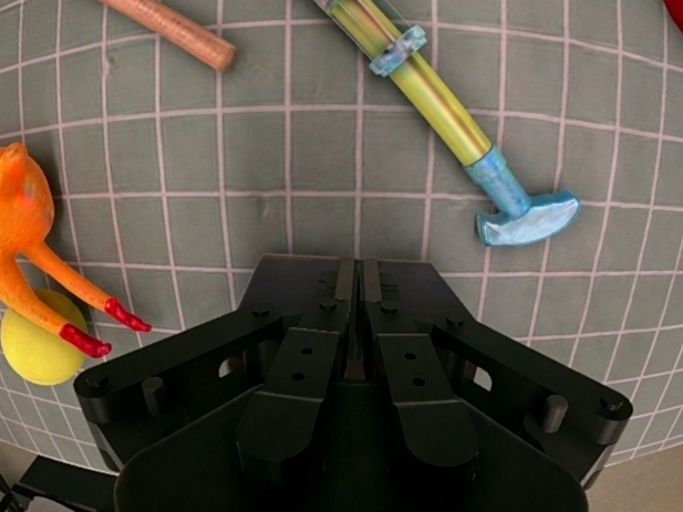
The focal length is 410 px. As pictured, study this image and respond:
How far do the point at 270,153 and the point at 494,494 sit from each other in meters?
0.198

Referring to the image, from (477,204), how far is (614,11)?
0.150 meters

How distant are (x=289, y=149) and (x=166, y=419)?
0.167m

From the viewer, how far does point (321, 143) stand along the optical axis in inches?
8.49

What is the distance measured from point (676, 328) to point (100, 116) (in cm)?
44.1

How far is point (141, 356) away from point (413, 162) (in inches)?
6.79

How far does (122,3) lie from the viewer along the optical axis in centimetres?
17.6

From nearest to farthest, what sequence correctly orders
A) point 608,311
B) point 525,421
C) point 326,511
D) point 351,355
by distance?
point 326,511 → point 525,421 → point 351,355 → point 608,311

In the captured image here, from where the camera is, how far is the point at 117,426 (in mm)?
74

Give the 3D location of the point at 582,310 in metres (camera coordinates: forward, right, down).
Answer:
(0.245, 0.162, 0.038)

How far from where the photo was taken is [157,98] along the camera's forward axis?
0.686ft

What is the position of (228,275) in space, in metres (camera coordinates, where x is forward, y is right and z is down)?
(0.247, -0.069, 0.012)

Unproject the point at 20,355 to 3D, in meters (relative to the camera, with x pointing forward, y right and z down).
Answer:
(0.203, -0.204, 0.065)

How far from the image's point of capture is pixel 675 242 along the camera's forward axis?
0.225 m

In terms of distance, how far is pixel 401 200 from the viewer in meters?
0.225

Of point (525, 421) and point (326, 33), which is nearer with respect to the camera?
point (525, 421)

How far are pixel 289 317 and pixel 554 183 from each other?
0.590 feet

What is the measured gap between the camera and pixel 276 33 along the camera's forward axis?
0.195 meters

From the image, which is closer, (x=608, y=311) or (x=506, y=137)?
(x=506, y=137)

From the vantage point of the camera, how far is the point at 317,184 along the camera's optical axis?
0.732 feet

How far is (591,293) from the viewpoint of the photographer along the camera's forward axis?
24.0cm

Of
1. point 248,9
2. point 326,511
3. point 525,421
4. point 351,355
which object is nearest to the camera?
point 326,511

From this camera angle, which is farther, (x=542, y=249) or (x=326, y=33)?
(x=542, y=249)
